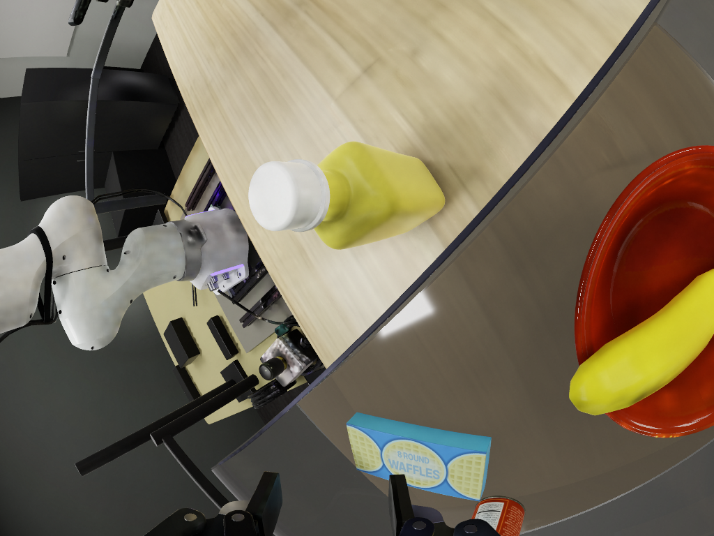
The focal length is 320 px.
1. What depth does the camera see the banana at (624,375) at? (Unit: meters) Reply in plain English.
About 0.099m.
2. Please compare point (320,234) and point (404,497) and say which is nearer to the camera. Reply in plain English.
Point (404,497) is in front.
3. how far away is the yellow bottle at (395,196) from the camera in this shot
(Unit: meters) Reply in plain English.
Its depth is about 0.137m.
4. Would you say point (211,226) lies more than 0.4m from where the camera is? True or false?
True
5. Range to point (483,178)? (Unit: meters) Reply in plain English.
The camera is 0.190m from point (483,178).
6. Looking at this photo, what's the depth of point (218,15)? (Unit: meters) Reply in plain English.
0.285m from the camera.
